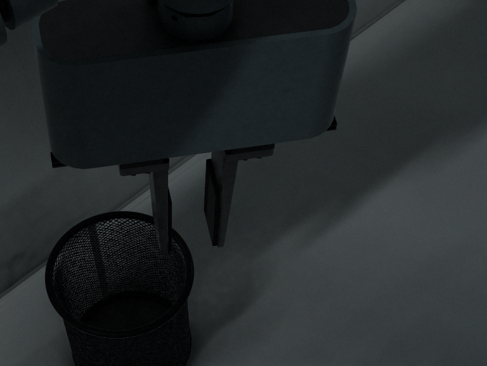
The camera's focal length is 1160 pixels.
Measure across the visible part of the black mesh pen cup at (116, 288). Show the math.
True size ≈ 9.1 cm
Endpoints: (46, 288), (191, 288)
Size in pixels = 191 - 46 = 145 px
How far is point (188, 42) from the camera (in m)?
0.556
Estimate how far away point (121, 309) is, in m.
0.830
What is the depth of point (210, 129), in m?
0.604
